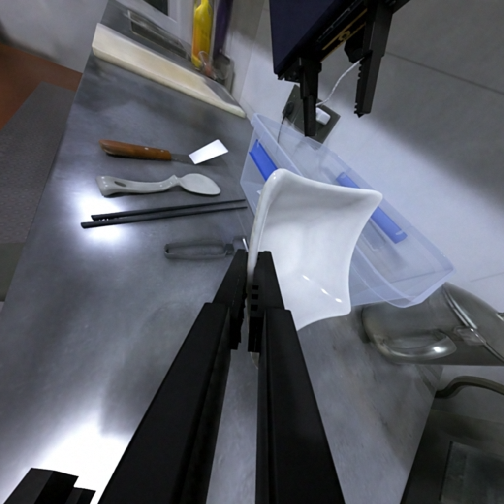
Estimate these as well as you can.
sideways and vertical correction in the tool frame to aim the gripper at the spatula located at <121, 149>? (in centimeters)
The alignment correction needed for the spatula located at <121, 149> in the end effector's frame is 25.4 centimeters to the left and 8.0 centimeters up.
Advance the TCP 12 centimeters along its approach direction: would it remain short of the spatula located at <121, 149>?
yes
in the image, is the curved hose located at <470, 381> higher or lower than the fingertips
In the image, the curved hose located at <470, 381> appears lower than the fingertips.
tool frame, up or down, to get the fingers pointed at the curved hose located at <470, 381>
In the gripper's frame, pointing straight at the curved hose located at <470, 381> requires the gripper to move down.
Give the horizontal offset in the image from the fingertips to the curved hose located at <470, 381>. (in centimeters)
Looks like 33.0 centimeters to the right.
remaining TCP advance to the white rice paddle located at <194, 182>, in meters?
About 0.267 meters, forward only.
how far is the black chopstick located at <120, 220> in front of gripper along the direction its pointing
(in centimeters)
12.6 centimeters ahead.
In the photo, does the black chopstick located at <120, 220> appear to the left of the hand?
yes
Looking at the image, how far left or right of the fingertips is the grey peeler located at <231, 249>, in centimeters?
About 4.5 centimeters to the left, I think.
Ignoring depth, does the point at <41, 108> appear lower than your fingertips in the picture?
No.
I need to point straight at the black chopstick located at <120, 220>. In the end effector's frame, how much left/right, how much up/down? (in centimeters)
It's 19.2 centimeters to the left and 1.7 centimeters down.
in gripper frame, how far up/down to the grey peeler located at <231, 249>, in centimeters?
The up/down move of the end effector in its own frame that lines it up with the grey peeler located at <231, 249> is 7.1 centimeters down.
